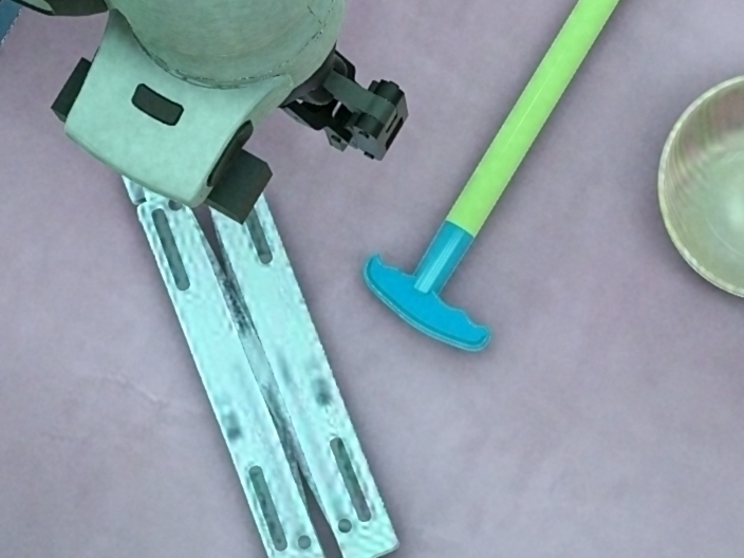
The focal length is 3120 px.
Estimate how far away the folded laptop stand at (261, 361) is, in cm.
164.9
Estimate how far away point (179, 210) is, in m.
1.660
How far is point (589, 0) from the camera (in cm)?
167.2
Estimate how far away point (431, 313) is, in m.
1.642
